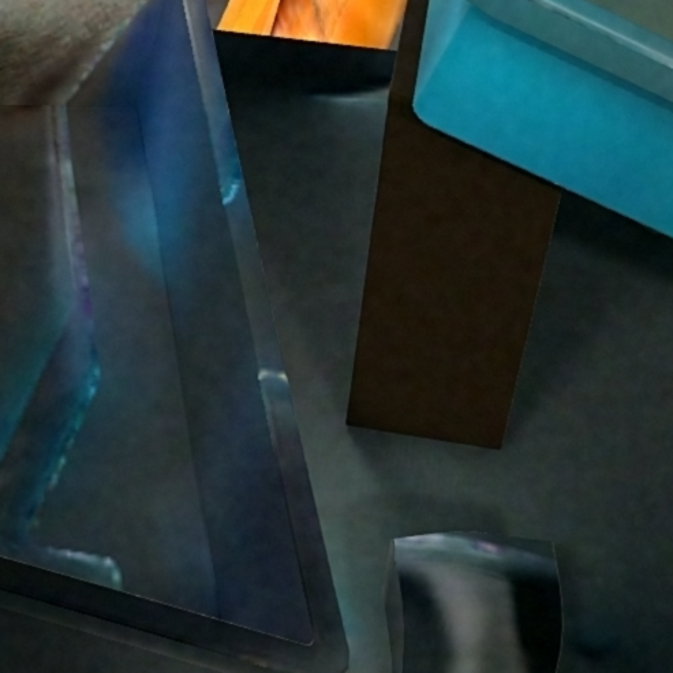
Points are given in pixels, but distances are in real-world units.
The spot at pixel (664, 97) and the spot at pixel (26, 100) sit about 27.7 cm from each other.
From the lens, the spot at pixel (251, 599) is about 47.5 cm away.
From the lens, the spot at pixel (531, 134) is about 46.4 cm away.
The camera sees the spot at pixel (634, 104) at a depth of 45.2 cm.
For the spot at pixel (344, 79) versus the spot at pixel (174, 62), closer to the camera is the spot at pixel (174, 62).
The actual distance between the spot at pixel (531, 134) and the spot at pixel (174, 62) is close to 17.0 cm.
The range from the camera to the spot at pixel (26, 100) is 61.8 cm.
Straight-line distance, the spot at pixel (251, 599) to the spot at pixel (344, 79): 32.6 cm.
